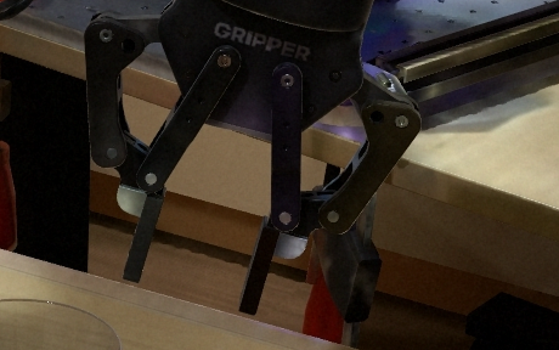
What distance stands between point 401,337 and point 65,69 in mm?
1371

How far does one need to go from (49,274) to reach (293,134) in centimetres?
32.7

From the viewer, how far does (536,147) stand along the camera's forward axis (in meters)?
1.39

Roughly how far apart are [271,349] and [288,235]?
8.74 inches

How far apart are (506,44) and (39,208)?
37.4 centimetres

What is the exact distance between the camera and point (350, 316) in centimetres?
137.6

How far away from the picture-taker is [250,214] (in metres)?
2.97

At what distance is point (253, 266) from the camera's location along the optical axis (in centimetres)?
96.7

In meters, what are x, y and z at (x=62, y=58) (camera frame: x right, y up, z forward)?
(-0.135, 0.072, 1.497)

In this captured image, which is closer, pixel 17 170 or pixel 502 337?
pixel 17 170

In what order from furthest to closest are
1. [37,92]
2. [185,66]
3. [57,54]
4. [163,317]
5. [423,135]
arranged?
[37,92] > [57,54] > [423,135] > [163,317] > [185,66]

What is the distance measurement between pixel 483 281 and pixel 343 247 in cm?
147.5

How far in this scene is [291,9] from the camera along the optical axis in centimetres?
91.4

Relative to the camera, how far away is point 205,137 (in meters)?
2.88

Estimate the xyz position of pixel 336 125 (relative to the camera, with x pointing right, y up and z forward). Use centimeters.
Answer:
(3.3, 2.9, 140.0)

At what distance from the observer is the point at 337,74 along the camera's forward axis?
94.6 cm

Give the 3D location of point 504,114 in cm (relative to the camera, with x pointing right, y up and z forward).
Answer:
(13.5, 3.6, 142.8)

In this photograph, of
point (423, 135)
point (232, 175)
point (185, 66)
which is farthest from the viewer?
point (232, 175)

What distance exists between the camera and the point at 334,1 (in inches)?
36.18

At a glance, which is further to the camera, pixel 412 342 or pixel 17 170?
pixel 412 342

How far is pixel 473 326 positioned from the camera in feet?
8.85

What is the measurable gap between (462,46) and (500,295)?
4.418 ft
